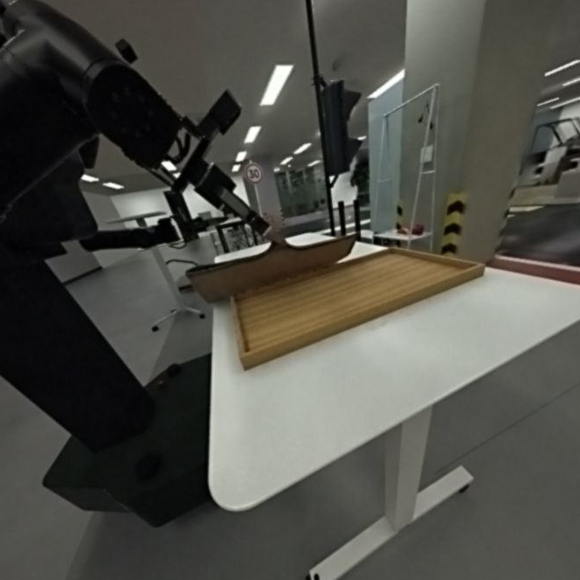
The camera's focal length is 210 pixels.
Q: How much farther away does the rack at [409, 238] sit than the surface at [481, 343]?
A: 67.2 inches
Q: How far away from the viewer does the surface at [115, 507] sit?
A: 27.2 inches
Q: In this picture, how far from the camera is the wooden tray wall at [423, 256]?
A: 20.5 inches
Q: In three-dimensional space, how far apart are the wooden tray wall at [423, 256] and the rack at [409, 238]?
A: 66.7 inches
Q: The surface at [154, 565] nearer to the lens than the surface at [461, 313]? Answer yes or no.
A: no
